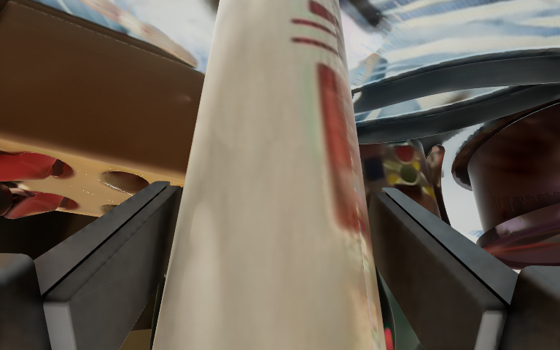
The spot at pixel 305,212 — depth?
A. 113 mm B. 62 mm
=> B
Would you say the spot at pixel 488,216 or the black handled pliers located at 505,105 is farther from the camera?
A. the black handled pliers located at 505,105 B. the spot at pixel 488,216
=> B
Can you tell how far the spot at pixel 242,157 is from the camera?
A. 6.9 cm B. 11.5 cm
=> A
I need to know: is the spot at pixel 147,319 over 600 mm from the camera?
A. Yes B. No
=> B
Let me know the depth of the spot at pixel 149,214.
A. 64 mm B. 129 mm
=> A
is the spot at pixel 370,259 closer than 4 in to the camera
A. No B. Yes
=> B
